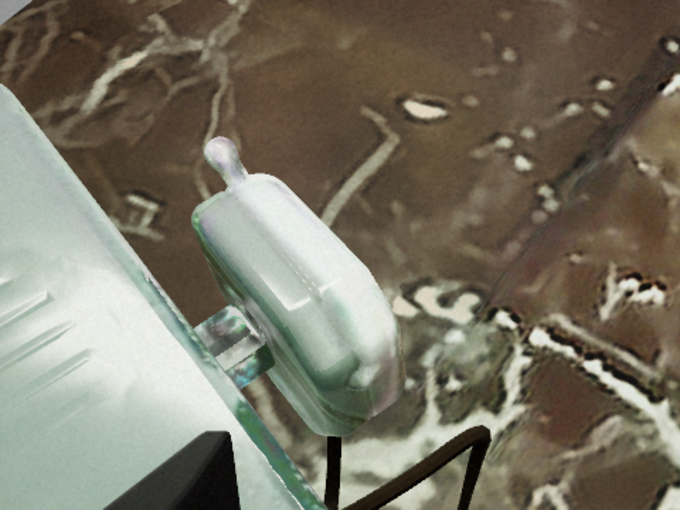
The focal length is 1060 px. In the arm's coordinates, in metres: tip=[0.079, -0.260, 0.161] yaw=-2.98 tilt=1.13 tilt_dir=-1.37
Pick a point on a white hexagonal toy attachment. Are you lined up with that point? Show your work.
White hexagonal toy attachment: at (267, 230)
Where the gripper would land if lowered vertically: below the image
Offset right in the image ≈ -0.039 m
Offset up in the image ≈ 0.065 m
Image right, in the arm's axes = (cos(yaw), sin(yaw)) = (cos(-2.98), sin(-2.98)) = (-0.987, -0.161)
Image up, in the arm's axes = (-sin(yaw), cos(yaw)) = (0.161, -0.987)
Move = offset right · image right + offset up · image up = -0.039 · (-0.987, -0.161) + 0.065 · (0.161, -0.987) = (0.049, -0.058) m
New position = tip + move = (0.079, -0.260) + (0.049, -0.058) = (0.128, -0.318) m
Length of the move = √(0.049² + (-0.058)²) = 0.076 m
Lined up (within 0.02 m)? 0.076 ≥ 0.02, so no
